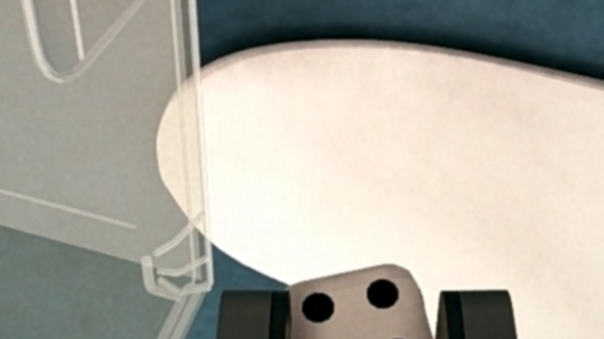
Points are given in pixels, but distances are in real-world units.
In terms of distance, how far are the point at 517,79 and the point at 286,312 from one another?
0.622ft

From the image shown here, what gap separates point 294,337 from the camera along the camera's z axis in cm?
12.2

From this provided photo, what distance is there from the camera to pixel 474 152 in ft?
0.981

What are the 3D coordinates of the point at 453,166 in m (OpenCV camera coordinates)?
(0.040, -0.001, 0.303)

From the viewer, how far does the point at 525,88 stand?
0.290 m

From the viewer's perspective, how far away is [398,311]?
0.122m

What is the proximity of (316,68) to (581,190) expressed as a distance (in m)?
0.076

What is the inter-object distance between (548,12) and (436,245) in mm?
73

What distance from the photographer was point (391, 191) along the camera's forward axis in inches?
12.42

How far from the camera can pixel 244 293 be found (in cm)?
11.5

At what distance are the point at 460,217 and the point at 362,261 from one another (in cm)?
4.1

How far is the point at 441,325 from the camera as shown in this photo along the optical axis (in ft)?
0.384

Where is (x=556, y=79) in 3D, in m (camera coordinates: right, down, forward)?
(0.064, -0.022, 0.288)

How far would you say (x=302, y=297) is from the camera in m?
0.123

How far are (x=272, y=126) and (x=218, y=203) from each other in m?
0.041

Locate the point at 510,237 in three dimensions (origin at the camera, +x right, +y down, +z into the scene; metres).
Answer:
(0.055, 0.018, 0.305)

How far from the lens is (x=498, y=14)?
0.945 ft
